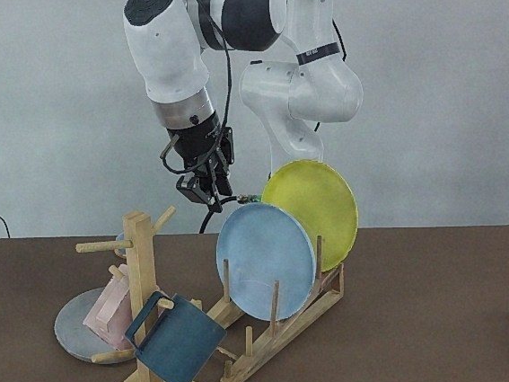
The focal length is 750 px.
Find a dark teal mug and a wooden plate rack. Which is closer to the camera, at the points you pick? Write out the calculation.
Dark teal mug: at (189, 349), depth ~ 91.8 cm
Wooden plate rack: at (255, 359), depth ~ 111.5 cm
Compare the depths: 91.8 < 111.5
Answer: dark teal mug
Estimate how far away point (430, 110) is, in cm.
190.9
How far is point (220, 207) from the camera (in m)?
1.132
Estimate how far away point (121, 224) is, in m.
2.116
